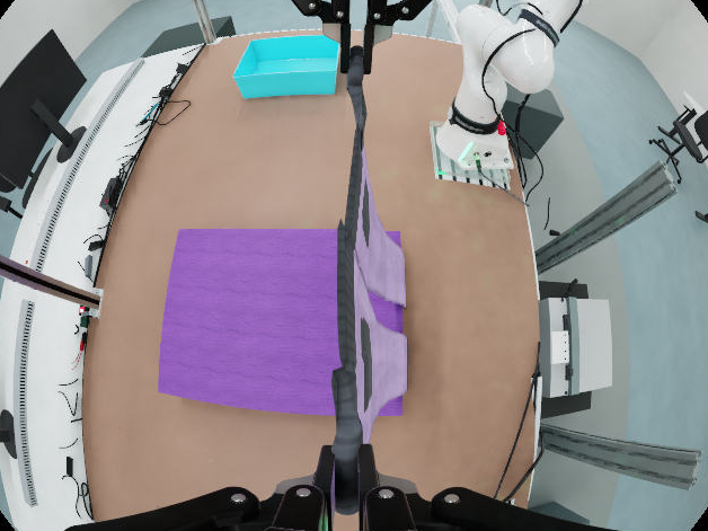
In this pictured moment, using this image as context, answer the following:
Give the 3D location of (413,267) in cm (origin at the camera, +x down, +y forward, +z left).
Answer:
(0.5, 66.0, -13.4)

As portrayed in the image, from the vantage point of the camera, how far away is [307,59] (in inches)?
35.05

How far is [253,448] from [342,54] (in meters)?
0.677

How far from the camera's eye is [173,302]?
0.537 metres

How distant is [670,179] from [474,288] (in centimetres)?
57.2

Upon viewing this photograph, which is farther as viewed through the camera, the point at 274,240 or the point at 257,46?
the point at 257,46

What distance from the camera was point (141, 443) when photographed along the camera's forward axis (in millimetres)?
503

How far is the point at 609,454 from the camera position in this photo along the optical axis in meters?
0.439

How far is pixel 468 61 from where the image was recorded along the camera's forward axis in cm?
49.1

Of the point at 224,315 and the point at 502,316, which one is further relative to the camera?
the point at 502,316

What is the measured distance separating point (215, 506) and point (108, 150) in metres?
1.248

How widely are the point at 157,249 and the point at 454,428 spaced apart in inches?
33.04

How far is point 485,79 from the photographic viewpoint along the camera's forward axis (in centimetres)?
50.8

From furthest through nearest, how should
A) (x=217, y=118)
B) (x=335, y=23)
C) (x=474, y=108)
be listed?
(x=217, y=118) > (x=474, y=108) > (x=335, y=23)

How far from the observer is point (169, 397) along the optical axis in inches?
21.56

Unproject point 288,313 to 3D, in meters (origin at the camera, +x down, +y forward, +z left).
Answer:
(0.091, 0.539, 0.123)

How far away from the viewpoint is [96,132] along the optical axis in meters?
0.807
